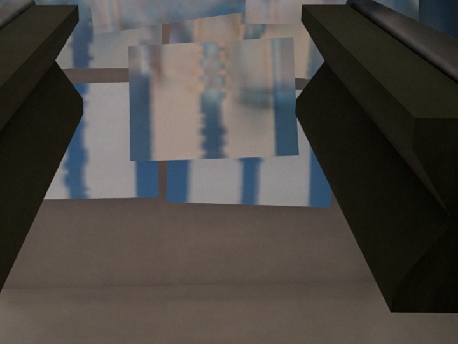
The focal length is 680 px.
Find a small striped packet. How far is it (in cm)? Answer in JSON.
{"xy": [194, 104], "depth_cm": 12.5}
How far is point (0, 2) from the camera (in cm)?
13.6
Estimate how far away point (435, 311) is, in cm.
6.4
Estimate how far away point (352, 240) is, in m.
0.131
